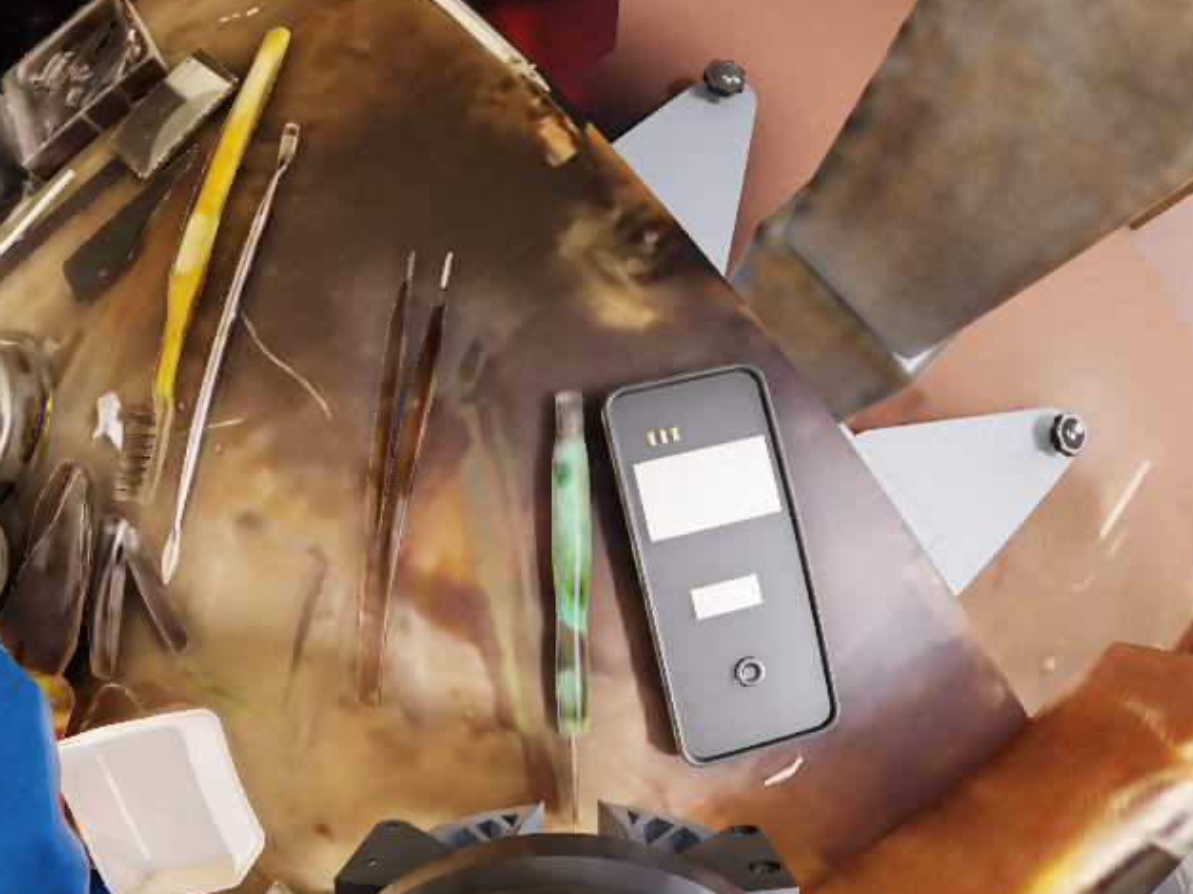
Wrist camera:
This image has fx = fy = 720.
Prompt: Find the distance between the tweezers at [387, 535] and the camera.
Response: 21.1cm.

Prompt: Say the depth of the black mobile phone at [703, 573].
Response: 20.4cm.

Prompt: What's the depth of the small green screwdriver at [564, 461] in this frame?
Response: 20.6cm.

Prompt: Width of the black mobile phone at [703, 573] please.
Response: 5.1cm.

